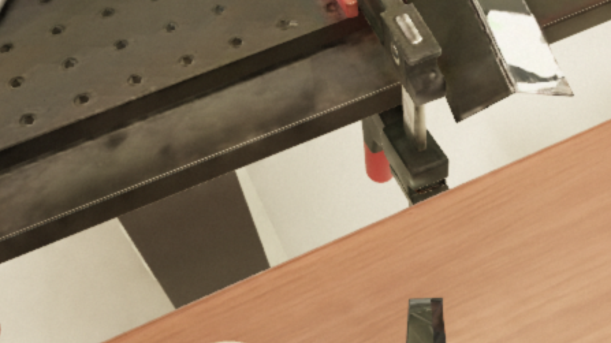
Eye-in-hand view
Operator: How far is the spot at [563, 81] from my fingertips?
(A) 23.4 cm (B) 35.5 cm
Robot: A
